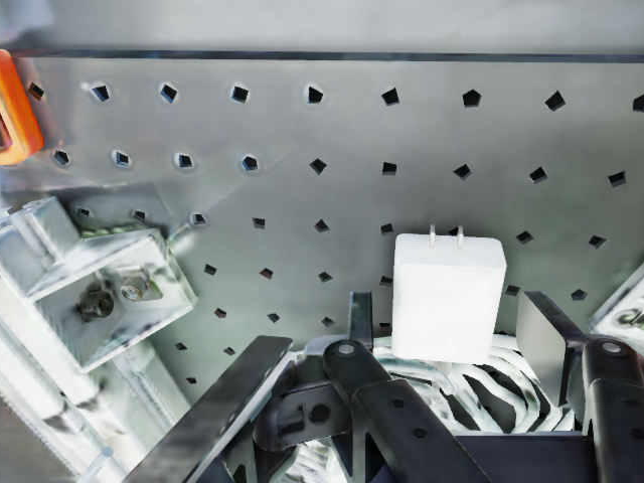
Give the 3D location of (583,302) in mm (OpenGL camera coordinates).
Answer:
(103, -24, -179)

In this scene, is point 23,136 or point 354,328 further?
point 23,136

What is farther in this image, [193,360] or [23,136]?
[193,360]

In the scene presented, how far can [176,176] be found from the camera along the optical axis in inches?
7.14

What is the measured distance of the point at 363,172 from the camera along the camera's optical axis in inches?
6.52

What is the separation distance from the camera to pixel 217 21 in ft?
0.519

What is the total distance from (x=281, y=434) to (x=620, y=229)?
0.134 metres

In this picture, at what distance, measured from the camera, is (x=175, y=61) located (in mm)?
156

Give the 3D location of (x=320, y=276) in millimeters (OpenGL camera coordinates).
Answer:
(0, -15, -198)

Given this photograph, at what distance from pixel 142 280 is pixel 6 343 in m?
0.055

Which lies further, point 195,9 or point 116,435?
point 116,435

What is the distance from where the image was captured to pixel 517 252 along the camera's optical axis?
0.172m

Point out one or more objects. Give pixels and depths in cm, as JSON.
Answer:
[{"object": "white power adapter", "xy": [441, 319], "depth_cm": 17.1}]

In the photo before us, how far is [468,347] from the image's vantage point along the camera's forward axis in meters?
0.176

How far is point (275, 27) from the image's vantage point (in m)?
0.156

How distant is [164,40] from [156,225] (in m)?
0.072

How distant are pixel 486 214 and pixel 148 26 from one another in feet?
0.444

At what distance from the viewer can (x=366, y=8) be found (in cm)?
14.7
